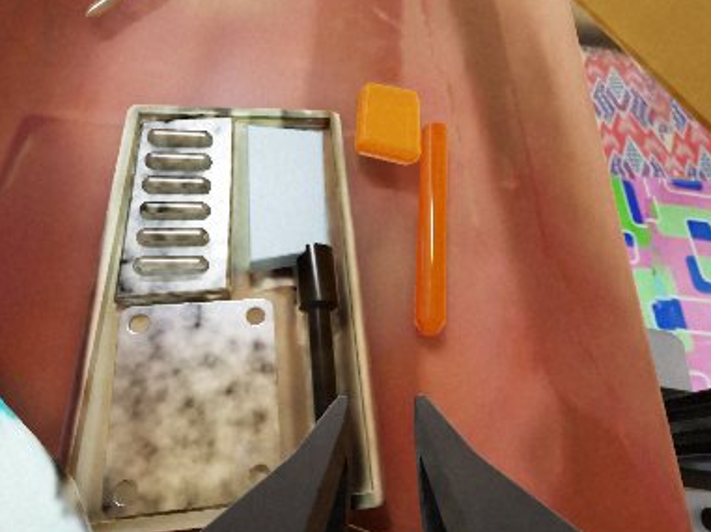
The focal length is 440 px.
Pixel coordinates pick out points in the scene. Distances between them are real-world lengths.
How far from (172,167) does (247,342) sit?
74mm

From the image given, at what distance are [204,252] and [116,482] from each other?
7.7cm

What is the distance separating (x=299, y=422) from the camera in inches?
5.51

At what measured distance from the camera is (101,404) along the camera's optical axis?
135mm

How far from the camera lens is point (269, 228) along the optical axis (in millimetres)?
158

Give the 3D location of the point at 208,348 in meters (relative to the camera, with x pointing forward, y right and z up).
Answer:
(0.145, -0.049, -0.027)

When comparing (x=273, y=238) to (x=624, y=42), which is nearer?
(x=624, y=42)

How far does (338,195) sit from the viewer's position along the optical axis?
0.583 ft

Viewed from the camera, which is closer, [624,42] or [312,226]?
[624,42]

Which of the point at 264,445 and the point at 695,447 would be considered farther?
the point at 695,447

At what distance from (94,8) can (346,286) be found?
176 millimetres

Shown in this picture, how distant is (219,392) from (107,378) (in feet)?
0.119

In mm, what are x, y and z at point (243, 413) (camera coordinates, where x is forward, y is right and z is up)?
(137, -36, -47)

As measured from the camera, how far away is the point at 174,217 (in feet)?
0.522

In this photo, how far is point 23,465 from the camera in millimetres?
118

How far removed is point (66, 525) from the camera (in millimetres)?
112

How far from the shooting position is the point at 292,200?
0.165 meters
